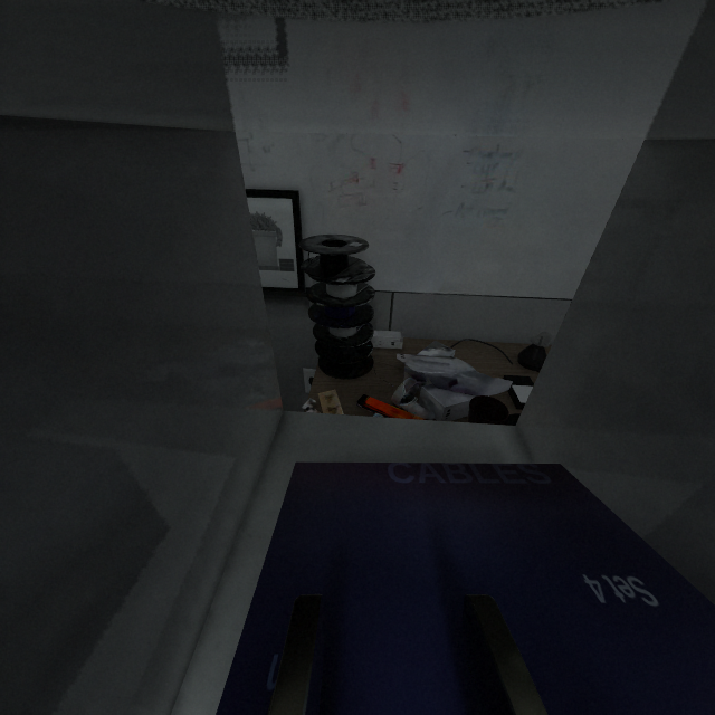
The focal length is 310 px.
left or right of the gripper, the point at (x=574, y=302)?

right

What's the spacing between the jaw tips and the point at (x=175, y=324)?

16.5 centimeters

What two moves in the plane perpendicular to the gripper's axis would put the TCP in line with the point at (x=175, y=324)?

left by 10.9 centimeters / up by 7.3 centimeters

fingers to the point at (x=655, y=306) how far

23.6 centimeters

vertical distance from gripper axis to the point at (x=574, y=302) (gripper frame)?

up by 8.5 centimeters

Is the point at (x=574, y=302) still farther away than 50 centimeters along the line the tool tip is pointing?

no

